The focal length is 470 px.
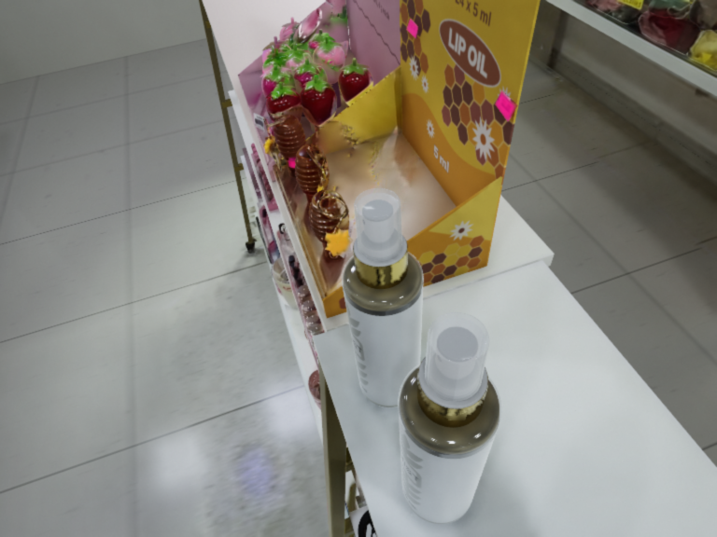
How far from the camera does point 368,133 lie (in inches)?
18.88

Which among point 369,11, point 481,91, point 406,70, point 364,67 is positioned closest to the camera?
point 481,91

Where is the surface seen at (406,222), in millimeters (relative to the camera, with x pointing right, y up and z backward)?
(41, 40, -403)

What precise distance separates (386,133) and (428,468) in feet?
1.19

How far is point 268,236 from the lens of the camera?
55.04 inches

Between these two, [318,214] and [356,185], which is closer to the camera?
[318,214]

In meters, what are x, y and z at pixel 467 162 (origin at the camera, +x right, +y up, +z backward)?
(0.085, 0.083, -0.367)

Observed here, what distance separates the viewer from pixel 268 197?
3.706 ft

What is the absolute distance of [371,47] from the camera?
0.54 m

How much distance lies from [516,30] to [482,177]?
0.11 metres

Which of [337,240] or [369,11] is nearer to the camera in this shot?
[337,240]

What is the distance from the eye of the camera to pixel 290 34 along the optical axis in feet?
1.76

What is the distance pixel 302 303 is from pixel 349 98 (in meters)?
0.47

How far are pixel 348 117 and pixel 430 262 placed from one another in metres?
0.18

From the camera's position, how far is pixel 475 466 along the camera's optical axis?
0.655ft

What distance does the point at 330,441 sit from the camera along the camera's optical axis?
44.0 cm

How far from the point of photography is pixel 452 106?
14.31 inches

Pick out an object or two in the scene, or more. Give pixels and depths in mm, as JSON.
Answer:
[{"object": "strawberry lip gloss", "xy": [313, 97], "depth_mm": 438}, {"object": "white spray bottle", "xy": [435, 452], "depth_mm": 184}]
